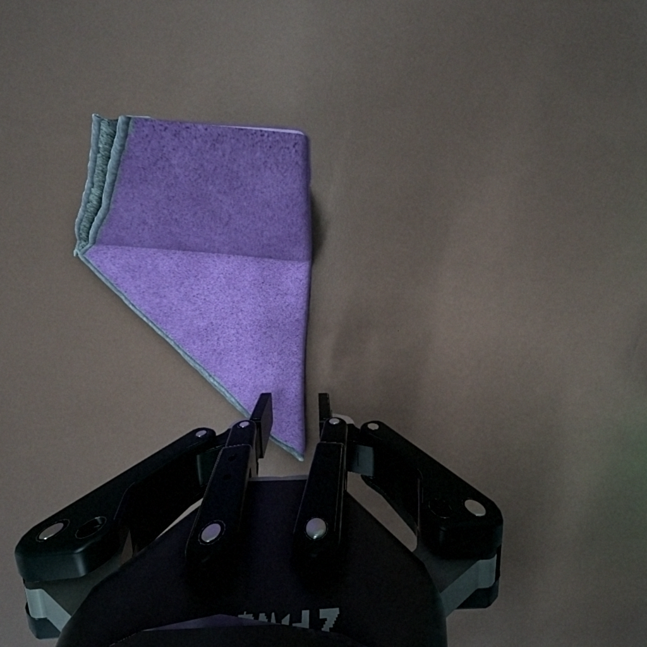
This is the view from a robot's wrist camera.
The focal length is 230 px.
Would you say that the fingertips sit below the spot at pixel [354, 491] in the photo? No.
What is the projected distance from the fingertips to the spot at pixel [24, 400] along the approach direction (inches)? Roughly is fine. About 1 inch.
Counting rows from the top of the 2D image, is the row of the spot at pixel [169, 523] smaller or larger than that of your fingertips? The row number is larger for the spot at pixel [169, 523].
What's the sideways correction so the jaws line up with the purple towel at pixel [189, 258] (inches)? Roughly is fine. 3 inches left.
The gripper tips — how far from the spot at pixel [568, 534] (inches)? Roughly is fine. About 12 inches.
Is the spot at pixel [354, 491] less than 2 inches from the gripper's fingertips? No.
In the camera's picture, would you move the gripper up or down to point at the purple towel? Up.
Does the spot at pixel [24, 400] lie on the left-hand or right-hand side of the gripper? Left.
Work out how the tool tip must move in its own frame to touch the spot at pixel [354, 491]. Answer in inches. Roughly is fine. It's 2 inches right, 4 inches down and 1 inch forward.
